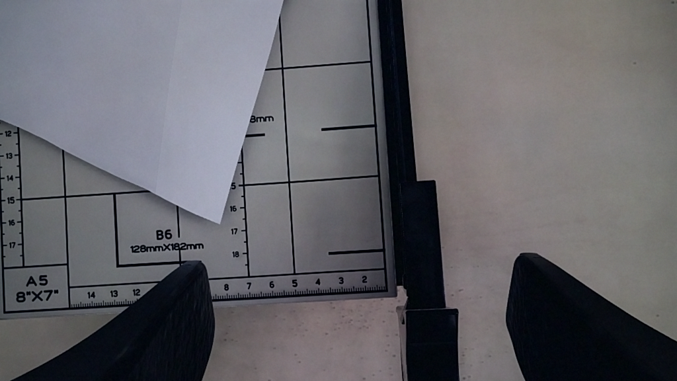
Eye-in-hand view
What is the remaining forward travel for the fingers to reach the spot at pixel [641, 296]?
Around 94mm

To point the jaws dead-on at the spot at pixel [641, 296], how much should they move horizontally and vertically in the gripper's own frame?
Right 142mm, down 72mm

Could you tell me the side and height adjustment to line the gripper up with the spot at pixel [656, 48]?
Right 150mm, up 39mm

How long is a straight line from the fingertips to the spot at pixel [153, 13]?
Around 161mm

